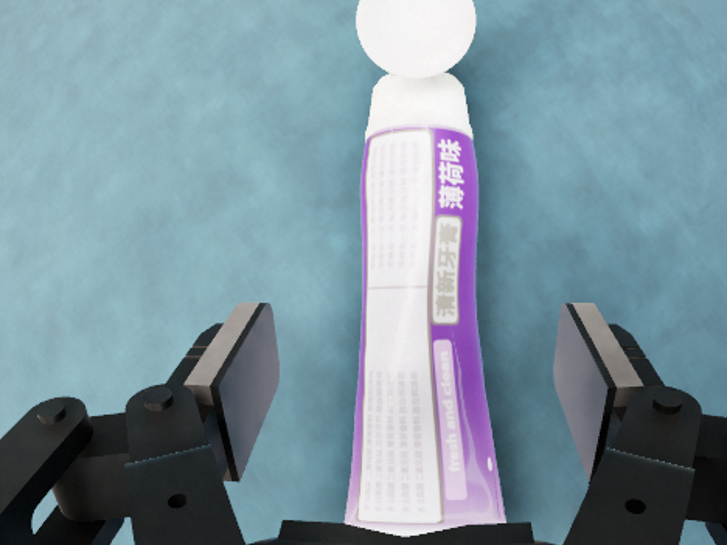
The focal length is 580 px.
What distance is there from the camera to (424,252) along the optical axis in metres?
0.156

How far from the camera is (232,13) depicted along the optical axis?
211 millimetres

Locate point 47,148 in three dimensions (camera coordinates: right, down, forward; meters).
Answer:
(-0.131, -0.050, 0.212)

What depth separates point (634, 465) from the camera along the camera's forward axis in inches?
2.49

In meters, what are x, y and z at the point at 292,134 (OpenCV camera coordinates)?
(-0.025, -0.048, 0.201)

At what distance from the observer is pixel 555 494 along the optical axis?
0.572 ft

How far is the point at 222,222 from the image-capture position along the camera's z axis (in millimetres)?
199

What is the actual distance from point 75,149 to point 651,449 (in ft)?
0.724

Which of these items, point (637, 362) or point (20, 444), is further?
point (637, 362)

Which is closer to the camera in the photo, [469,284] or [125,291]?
[469,284]

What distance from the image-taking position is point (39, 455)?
0.252 ft

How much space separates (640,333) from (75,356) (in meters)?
0.201

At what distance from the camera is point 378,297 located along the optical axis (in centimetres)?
15.9

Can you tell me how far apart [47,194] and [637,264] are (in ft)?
0.731

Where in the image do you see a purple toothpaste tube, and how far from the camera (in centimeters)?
[410,284], 15.5 centimeters

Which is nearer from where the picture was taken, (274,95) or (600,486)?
(600,486)

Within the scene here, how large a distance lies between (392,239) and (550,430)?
0.082 m

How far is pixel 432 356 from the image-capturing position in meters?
0.155
